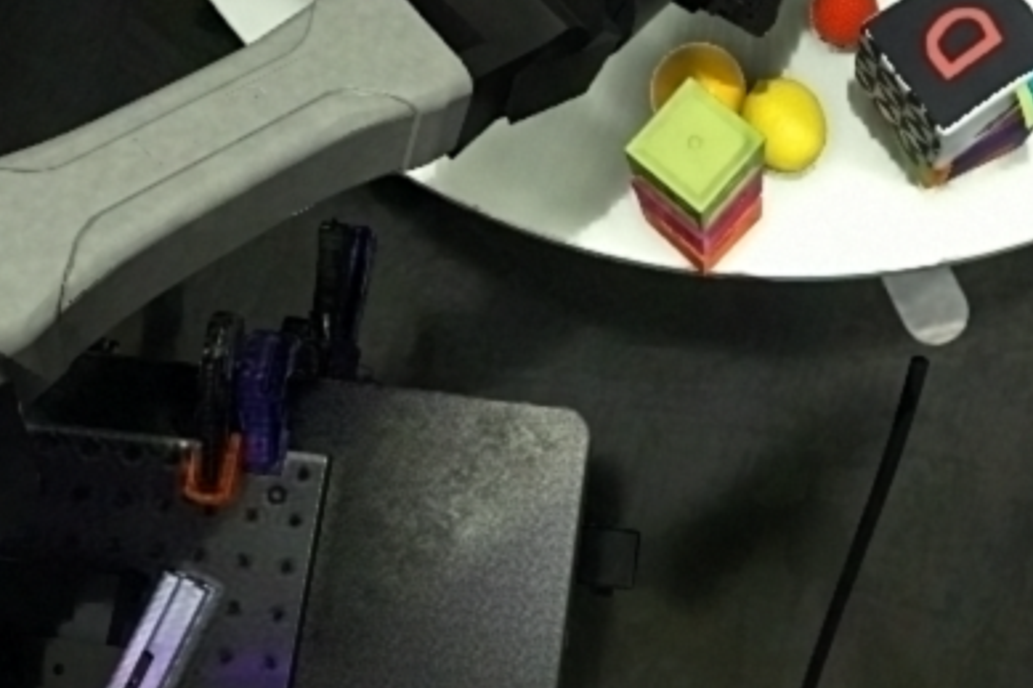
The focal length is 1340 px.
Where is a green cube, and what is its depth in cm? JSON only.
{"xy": [678, 144], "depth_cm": 70.7}
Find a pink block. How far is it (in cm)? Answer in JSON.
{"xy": [731, 219], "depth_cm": 79.6}
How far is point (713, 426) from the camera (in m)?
1.55
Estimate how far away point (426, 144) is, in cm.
49.6
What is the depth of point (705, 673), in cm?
148.2
